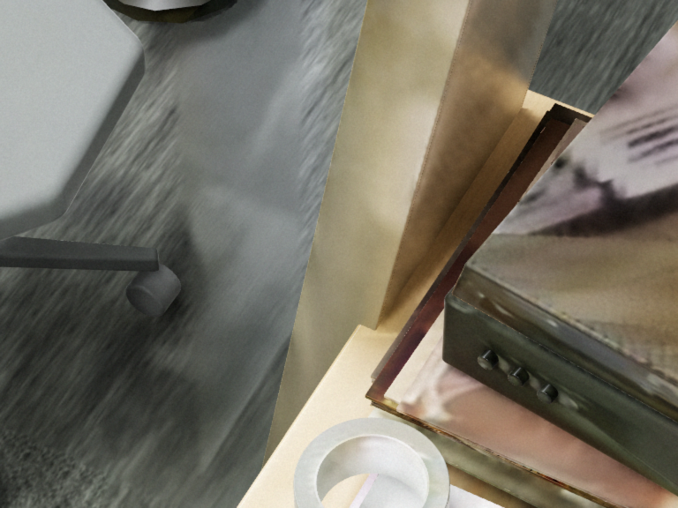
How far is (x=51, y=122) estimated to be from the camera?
2467 millimetres

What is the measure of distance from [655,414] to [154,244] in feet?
5.117

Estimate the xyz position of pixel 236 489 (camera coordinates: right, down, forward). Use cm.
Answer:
(-12.8, 29.2, 273.2)

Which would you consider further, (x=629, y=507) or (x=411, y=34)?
(x=629, y=507)

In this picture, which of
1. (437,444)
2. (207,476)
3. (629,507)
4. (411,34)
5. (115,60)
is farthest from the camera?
(207,476)

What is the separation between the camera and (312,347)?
177.6cm

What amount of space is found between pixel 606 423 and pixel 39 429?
138.5 cm

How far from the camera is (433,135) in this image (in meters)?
1.508

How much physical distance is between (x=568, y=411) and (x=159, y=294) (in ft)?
4.471

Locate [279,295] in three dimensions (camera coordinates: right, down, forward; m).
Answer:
(-0.079, 0.054, 2.918)

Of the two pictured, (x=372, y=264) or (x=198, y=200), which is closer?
(x=372, y=264)

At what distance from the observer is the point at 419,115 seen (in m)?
1.492

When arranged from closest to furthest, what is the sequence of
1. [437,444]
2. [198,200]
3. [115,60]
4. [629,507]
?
1. [629,507]
2. [437,444]
3. [115,60]
4. [198,200]

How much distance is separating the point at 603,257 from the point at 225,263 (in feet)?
4.818

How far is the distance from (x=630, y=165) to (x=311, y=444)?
12.09 inches

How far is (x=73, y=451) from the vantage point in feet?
9.080

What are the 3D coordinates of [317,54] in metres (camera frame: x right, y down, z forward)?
(-0.031, -0.289, 3.188)

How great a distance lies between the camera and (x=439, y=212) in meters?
1.714

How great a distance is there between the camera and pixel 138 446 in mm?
2772

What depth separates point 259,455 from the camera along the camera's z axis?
9.061 feet

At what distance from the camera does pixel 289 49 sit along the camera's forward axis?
3.194m

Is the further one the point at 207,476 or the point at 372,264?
the point at 207,476

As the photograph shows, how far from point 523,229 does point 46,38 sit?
113.7 cm
